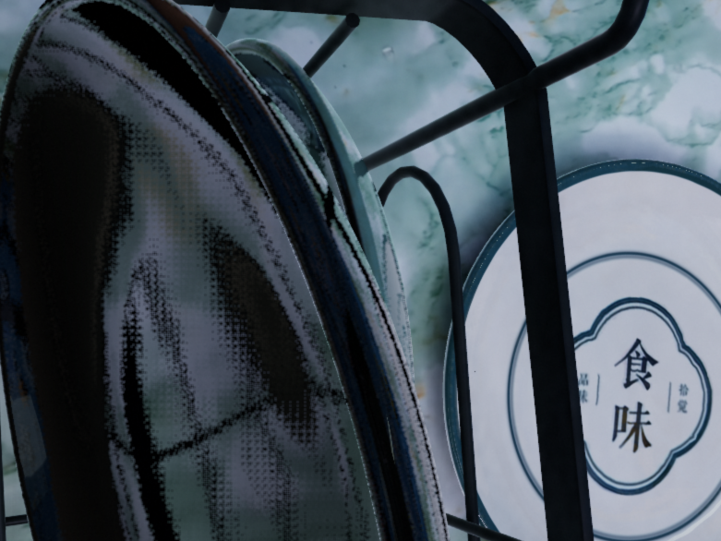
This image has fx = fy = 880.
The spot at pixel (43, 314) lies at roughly 19.1 cm from the camera.
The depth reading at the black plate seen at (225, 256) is 13.2 cm.
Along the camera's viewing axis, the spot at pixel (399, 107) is 33.6 cm out.
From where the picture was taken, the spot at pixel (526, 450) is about 33.7 cm away.
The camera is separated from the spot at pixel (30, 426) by 19.8 cm.
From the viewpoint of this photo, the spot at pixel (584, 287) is 35.1 cm away.
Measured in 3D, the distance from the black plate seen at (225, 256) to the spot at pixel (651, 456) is 27.5 cm.
